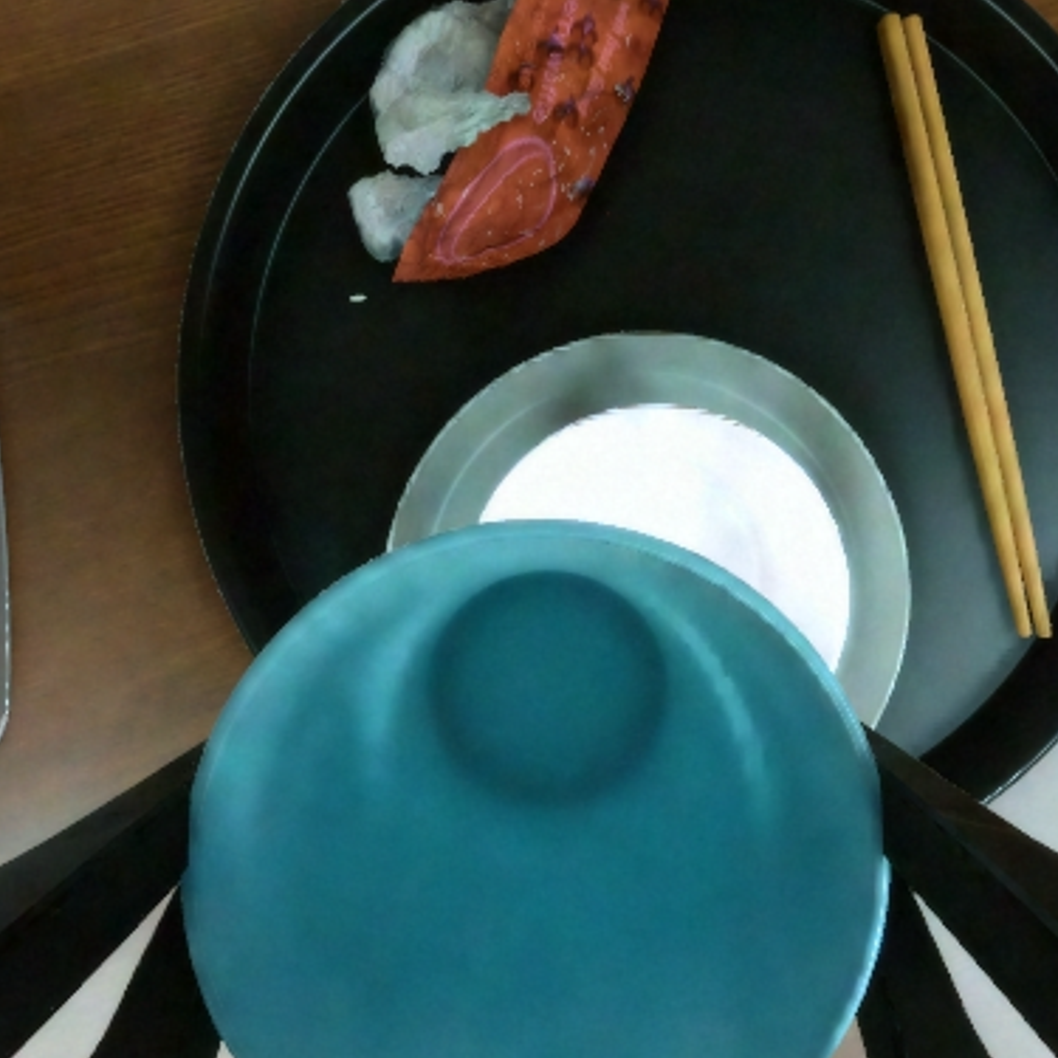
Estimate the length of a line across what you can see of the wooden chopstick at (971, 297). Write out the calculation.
Actual size ≈ 23.8 cm
Edges: (910, 17), (1046, 637)
Apparent size = sqrt((1046 - 910)^2 + (637 - 17)^2) = 635 px
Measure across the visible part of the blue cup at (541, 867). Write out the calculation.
Actual size ≈ 7.7 cm
Edges: (186, 867), (888, 867)
Apparent size = 888 - 186 = 702 px
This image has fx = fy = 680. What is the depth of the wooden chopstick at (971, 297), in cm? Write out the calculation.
Depth = focal length * actual size / apparent size = 680 * 23.8 / 635 = 25.5 cm
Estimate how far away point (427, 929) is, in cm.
10.7
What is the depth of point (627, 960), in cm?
10.5
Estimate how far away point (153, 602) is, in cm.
25.3
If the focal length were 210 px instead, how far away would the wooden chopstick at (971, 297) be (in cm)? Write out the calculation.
Depth = focal length * actual size / apparent size = 210 * 23.8 / 635 = 7.9 cm
